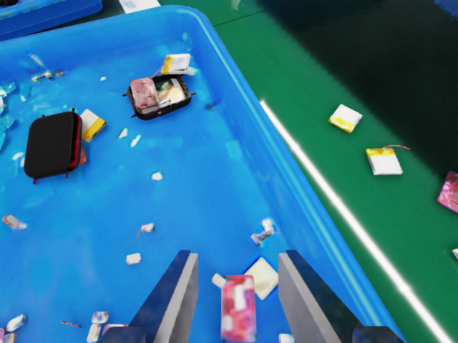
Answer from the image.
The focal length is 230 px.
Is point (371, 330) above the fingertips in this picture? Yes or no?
No
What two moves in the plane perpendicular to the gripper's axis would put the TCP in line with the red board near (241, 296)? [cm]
Right by 0.3 cm, then down by 2.3 cm
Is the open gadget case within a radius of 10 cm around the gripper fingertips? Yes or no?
No
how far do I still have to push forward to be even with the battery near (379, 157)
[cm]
7.0 cm
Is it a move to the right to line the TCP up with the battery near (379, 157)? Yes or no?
Yes
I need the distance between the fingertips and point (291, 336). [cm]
4.8 cm
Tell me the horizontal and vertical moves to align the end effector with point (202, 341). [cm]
Left by 1.6 cm, then down by 4.1 cm
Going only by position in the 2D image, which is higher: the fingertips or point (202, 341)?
The fingertips
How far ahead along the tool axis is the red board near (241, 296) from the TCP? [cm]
2.1 cm
